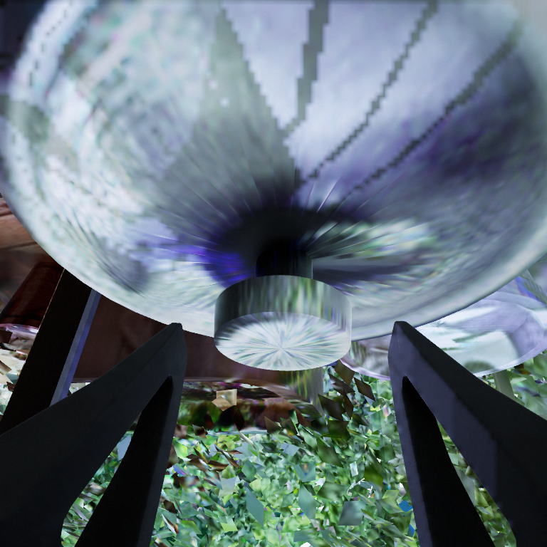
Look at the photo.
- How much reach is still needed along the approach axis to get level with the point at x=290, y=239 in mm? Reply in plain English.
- 19 mm or so.
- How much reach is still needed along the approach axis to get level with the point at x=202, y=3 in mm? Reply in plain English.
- 10 mm or so.
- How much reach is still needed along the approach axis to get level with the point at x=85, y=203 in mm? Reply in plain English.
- 25 mm or so.
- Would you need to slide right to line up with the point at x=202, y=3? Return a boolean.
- false
